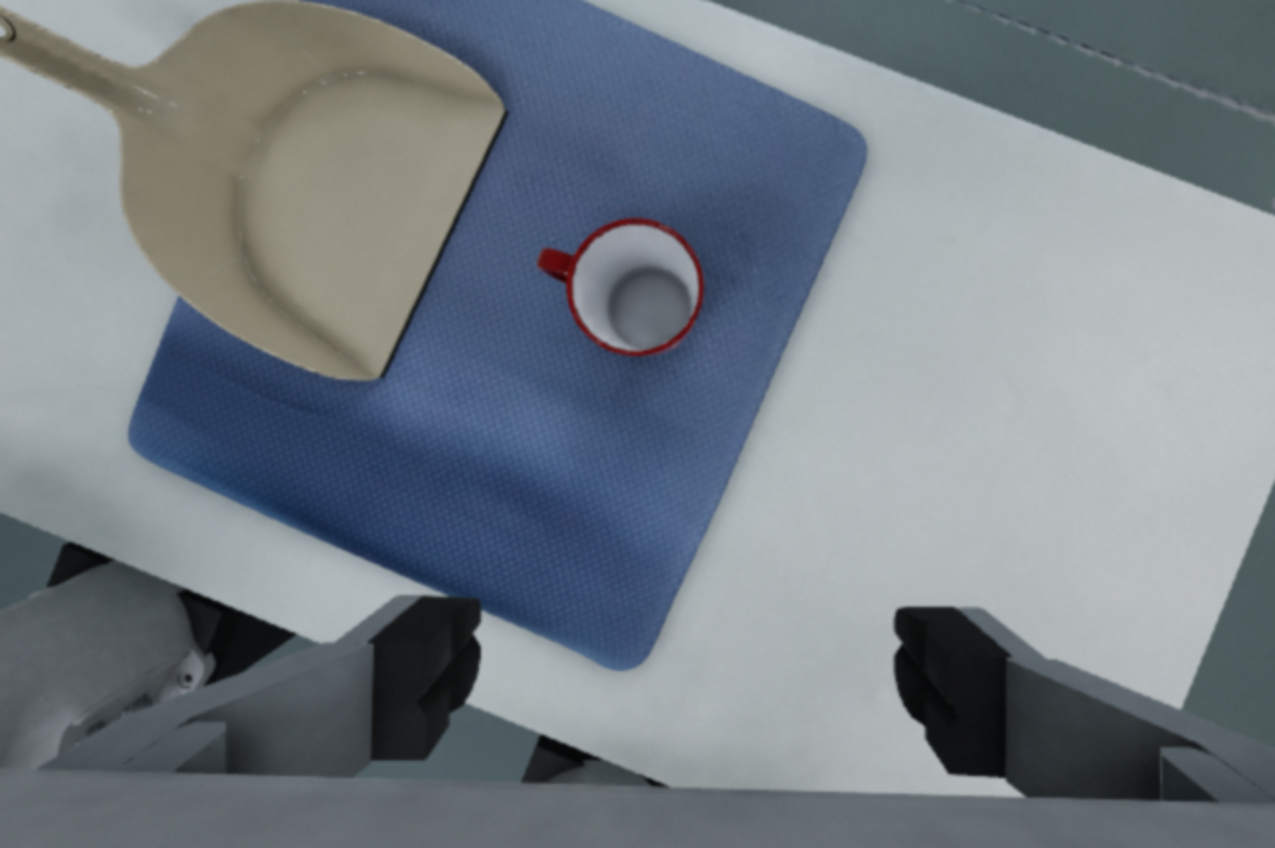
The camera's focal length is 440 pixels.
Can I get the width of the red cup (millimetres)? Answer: roughly 68 millimetres
